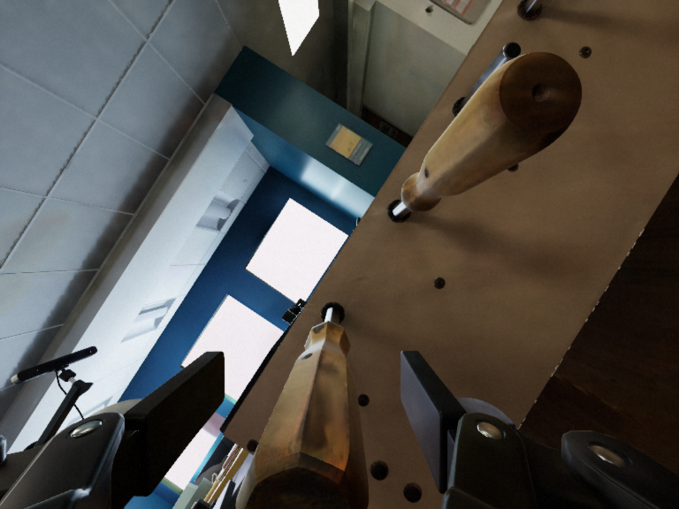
Prompt: For my depth test, please say which of pixel (420, 391) and pixel (565, 193) is the farther object.
Response: pixel (565, 193)

Prompt: Who's closer to the camera, the foosball rod at (505, 110) or pixel (541, 280)?
Response: the foosball rod at (505, 110)

Prompt: What's the range from the camera to pixel (373, 195)?
Response: 1970 millimeters

Prompt: What's the z-distance of pixel (523, 102) from the camera?
Response: 75 millimeters

